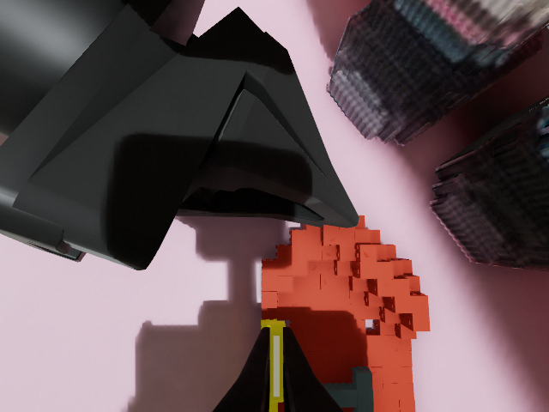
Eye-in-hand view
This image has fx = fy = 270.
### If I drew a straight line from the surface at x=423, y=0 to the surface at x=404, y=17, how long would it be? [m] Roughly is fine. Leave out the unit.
0.01

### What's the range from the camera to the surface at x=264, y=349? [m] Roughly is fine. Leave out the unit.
0.09

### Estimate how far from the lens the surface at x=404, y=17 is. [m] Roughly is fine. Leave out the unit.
0.11

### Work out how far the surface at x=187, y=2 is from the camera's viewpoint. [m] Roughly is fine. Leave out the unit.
0.08

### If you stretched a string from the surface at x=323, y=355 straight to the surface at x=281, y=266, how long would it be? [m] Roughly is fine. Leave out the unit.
0.05

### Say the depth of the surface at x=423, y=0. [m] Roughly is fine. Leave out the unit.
0.10

